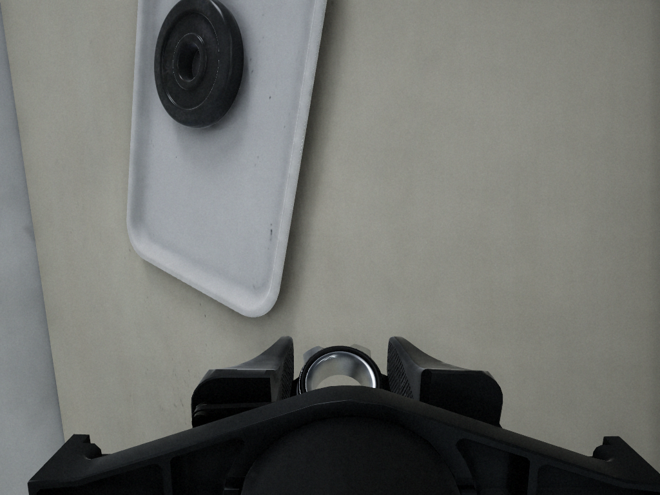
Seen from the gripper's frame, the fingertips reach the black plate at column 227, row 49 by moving 7.5 cm to the left, 16.9 cm up and 11.6 cm forward.
